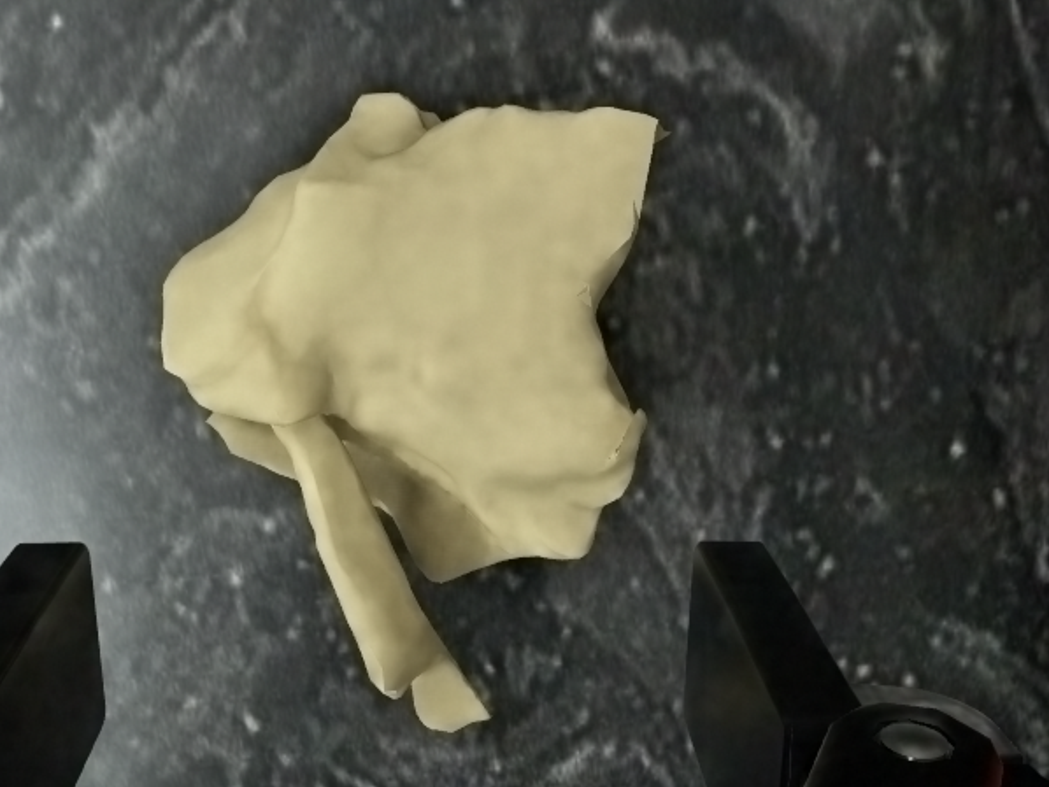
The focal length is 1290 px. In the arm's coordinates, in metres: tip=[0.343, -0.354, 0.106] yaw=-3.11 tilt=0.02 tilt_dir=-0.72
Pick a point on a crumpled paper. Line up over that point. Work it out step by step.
Crumpled paper: at (432, 407)
Spot straight below the gripper: (414, 461)
Gap right in the picture: about 0.003 m
Gap up in the picture: about 0.012 m
Picture right, in the arm's axes = (cos(yaw), sin(yaw)) = (cos(-3.11), sin(-3.11)) = (-1.000, -0.032)
Picture up, in the arm's axes = (-sin(yaw), cos(yaw)) = (0.032, -1.000)
Move = gap right * picture right + gap up * picture up = 0.003 * (-1.000, -0.032) + 0.012 * (0.032, -1.000) = (-0.003, -0.012) m
New position = tip + move = (0.343, -0.354) + (-0.003, -0.012) = (0.340, -0.366) m
Distance to move = sqrt((-0.003)^2 + (-0.012)^2) = 0.012 m
Lined up to begin with (within 0.02 m)? 0.012 < 0.02, so yes
